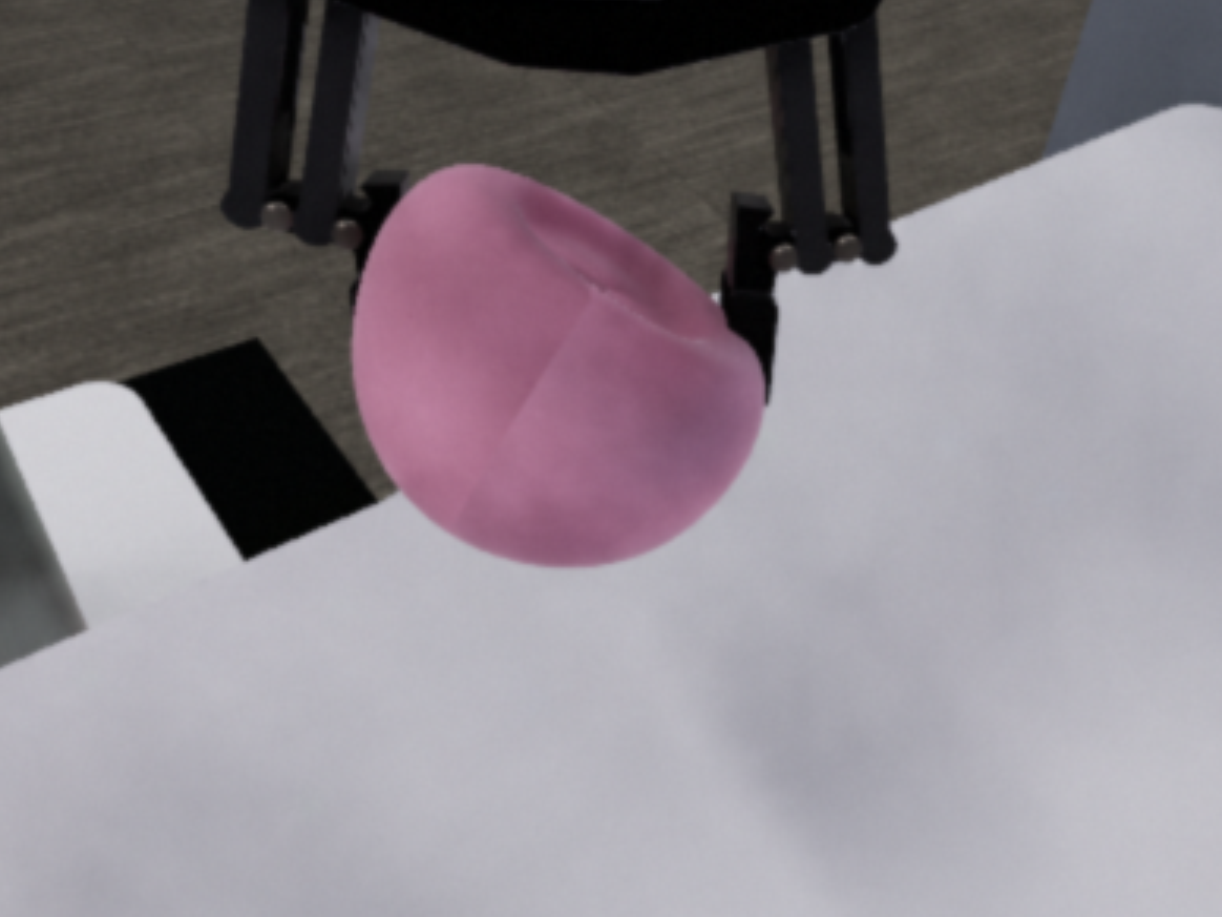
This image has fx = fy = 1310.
The physical width of the pink peach at (489, 313) comes out to 0.060 m.
Measured from the camera, the pink peach at (489, 313) is 0.174 m away.
